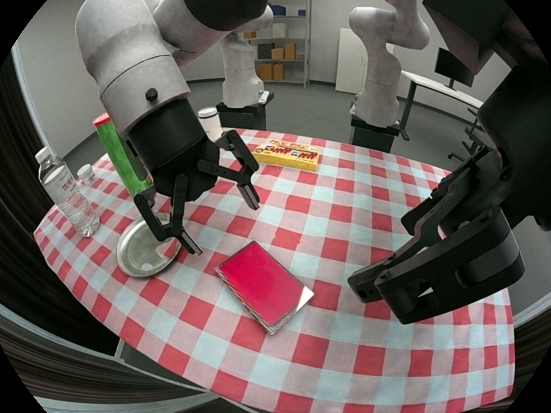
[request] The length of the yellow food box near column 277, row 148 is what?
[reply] 147 millimeters
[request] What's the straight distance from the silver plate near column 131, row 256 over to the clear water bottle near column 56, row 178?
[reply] 205 millimeters
